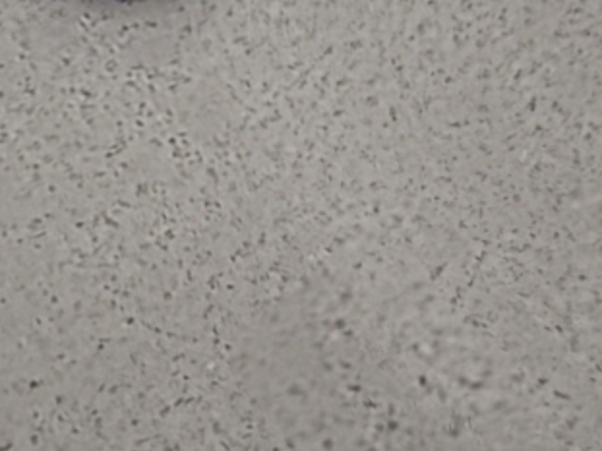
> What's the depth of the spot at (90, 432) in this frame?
Seen from the camera, the spot at (90, 432) lies at a depth of 12.3 inches.
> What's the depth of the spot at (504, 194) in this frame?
Seen from the camera, the spot at (504, 194) lies at a depth of 13.1 inches.
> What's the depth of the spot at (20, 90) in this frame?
Seen from the camera, the spot at (20, 90) lies at a depth of 14.8 inches.
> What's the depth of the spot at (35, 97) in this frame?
Seen from the camera, the spot at (35, 97) lies at a depth of 14.7 inches.
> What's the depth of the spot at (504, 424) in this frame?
Seen from the camera, the spot at (504, 424) lies at a depth of 11.7 inches.
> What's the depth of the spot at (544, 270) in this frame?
Seen from the camera, the spot at (544, 270) lies at a depth of 12.5 inches.
